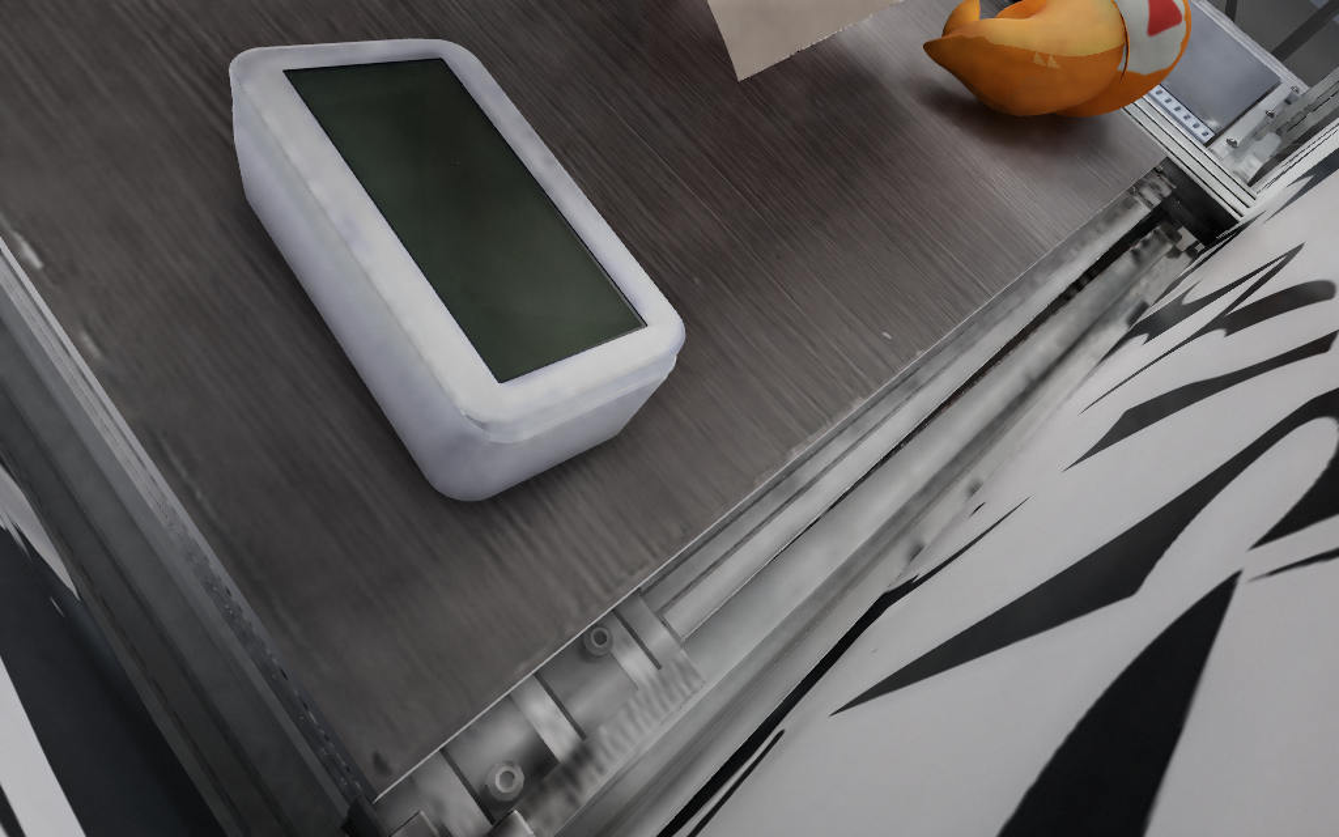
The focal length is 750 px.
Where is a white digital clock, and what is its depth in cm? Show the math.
Location: (450, 190)
Edge pixels: (324, 43), (586, 449)
Apparent size = √((586 − 324)² + (449 − 43)²) = 483 px
Physical size ≈ 13.6 cm
Depth = focal length × physical size ÷ apparent size = 750 × 13.6 ÷ 483 = 21.1 cm
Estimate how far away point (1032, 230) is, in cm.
43.9
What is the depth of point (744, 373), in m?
0.276
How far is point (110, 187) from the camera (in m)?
0.215
